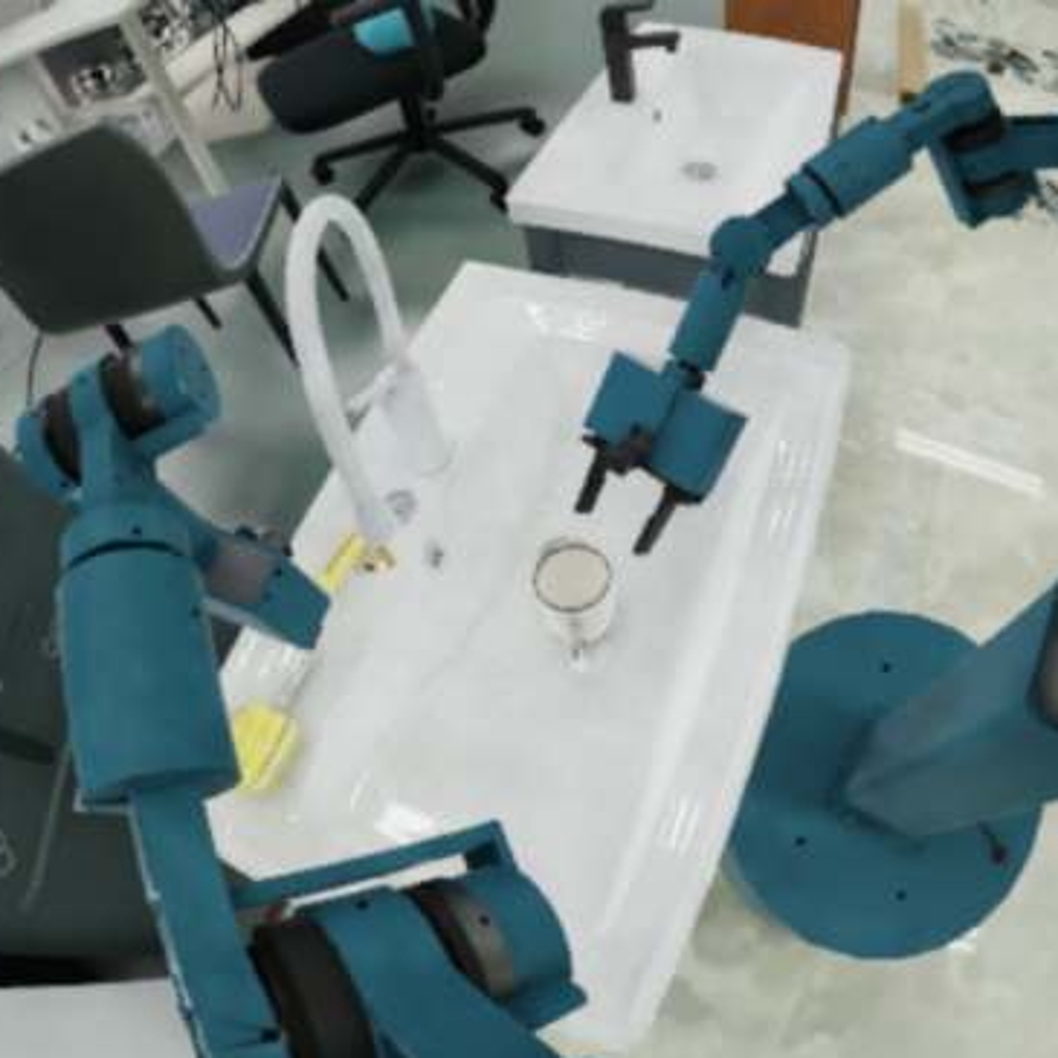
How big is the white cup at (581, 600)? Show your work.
True span ≈ 10.2 cm
Opposite edges: (556, 550), (599, 637)
Span in pixels = √((599 - 556)² + (637 - 550)²) = 97 px
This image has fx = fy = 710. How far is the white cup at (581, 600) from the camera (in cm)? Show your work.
Distance = focal length × true span / span in pixels = 710 × 10.2 / 97 = 74.7 cm
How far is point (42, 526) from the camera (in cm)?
60.6
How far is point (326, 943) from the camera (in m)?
0.220
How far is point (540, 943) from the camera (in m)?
0.252
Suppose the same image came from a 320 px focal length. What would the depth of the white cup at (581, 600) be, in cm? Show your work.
Distance = focal length × true span / span in pixels = 320 × 10.2 / 97 = 33.6 cm
